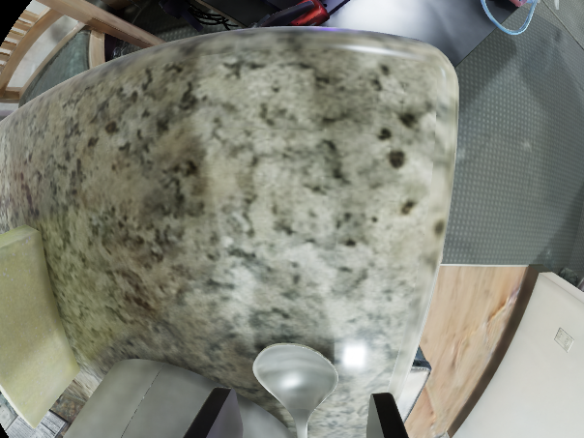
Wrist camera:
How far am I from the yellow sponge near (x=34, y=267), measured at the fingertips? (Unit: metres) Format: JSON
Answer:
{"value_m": 0.161}
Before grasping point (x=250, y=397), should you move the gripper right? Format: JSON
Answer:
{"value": false}
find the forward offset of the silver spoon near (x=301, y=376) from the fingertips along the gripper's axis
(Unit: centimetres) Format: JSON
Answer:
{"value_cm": 3.2}
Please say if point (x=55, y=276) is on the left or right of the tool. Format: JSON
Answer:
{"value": "left"}
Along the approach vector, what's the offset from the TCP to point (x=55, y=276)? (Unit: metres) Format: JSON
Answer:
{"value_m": 0.022}
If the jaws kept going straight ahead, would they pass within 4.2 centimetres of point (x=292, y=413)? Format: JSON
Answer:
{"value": true}
